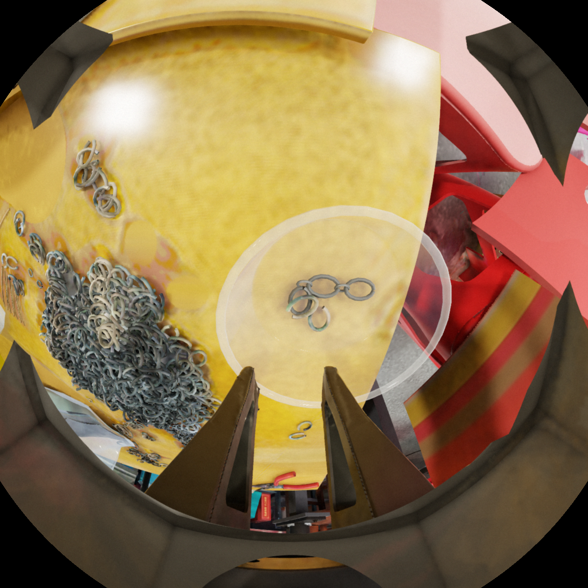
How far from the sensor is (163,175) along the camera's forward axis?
4.16 inches

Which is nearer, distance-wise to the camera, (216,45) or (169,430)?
(216,45)

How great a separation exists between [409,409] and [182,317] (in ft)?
0.94

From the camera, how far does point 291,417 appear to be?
8.24 inches

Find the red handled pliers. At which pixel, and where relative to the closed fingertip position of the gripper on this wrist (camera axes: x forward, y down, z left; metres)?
(277,478), offset (0.189, 0.246, 0.023)

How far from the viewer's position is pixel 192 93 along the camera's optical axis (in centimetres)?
8.5

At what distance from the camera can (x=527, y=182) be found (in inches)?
8.05

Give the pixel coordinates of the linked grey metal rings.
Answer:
(329, 295)

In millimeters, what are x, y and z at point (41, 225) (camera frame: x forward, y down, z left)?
(106, -53, 195)

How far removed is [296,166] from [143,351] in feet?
0.51

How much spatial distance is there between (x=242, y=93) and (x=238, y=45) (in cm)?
3.2

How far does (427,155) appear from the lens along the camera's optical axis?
0.346 feet

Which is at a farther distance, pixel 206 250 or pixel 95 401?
pixel 95 401

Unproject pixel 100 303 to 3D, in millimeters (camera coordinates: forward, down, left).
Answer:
(126, 7, 131)

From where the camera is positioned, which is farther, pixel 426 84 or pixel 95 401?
pixel 95 401

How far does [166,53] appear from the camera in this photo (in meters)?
0.07

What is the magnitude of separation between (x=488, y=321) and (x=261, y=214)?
10.10 inches

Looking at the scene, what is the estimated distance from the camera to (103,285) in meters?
0.13

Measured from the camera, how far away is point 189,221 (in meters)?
0.12
